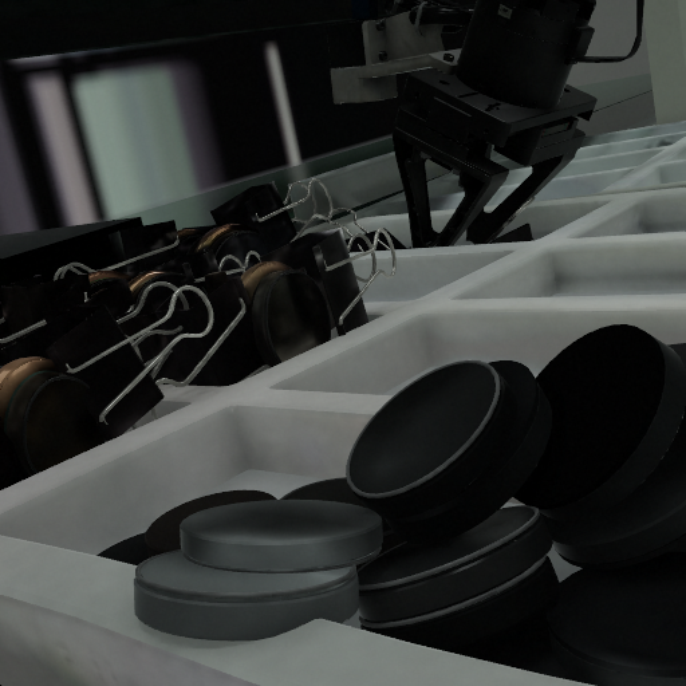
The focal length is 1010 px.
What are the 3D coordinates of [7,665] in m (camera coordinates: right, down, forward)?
(-0.071, 0.068, 0.214)

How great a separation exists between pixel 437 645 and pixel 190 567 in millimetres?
46

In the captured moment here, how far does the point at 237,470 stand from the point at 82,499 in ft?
0.188

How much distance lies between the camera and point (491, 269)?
444 millimetres

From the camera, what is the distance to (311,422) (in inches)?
11.44

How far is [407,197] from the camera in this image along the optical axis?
545 millimetres

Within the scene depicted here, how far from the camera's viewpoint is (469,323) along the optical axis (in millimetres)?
376

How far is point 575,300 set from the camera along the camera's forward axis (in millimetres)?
360

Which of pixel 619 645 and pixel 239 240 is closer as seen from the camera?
pixel 619 645

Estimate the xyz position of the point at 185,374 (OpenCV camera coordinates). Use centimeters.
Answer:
(-5.6, 1.1, 35.5)

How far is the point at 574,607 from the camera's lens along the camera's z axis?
0.585ft

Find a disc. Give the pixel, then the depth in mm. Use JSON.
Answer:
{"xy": [188, 600], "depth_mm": 166}

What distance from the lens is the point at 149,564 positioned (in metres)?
0.185

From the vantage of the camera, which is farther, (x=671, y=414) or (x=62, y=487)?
(x=62, y=487)

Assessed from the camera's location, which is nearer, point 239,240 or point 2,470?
point 2,470

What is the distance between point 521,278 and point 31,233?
660 mm

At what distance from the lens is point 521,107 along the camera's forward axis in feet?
1.660

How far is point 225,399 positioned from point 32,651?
0.125 meters
